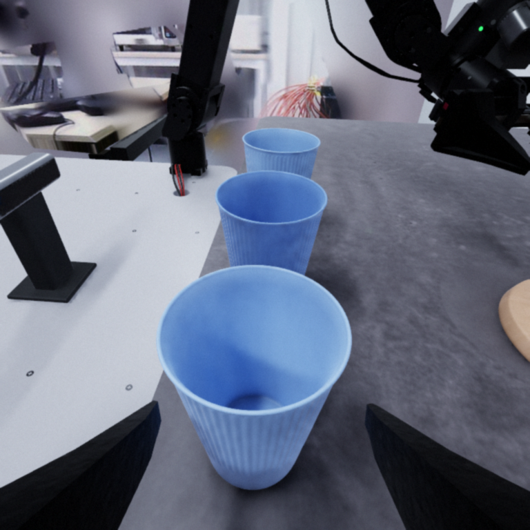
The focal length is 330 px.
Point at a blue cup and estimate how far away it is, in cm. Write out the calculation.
Location: (283, 228)
Opposite edges: (220, 214), (318, 226)
Span in pixels = sqrt((318 - 220)**2 + (226 - 214)**2) = 99 px
Real span ~ 7.3 cm
Distance from the camera = focal length * real span / span in pixels = 330 * 7.3 / 99 = 24.3 cm
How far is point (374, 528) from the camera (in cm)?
17.9
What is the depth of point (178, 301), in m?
0.160
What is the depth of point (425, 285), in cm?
34.2
